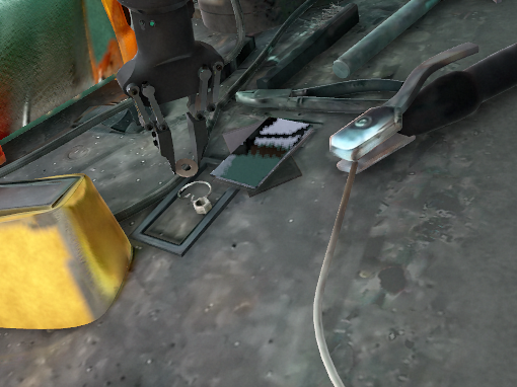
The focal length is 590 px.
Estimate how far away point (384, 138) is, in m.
0.489
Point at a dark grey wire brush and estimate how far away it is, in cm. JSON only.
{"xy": [278, 73], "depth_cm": 67.1}
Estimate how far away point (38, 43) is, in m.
0.694
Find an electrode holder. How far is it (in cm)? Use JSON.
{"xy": [358, 151], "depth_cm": 49.6}
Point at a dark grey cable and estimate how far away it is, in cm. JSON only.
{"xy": [20, 161], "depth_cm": 61.8}
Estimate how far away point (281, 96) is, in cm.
64.4
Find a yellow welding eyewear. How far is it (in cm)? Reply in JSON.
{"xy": [50, 247], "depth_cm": 45.4}
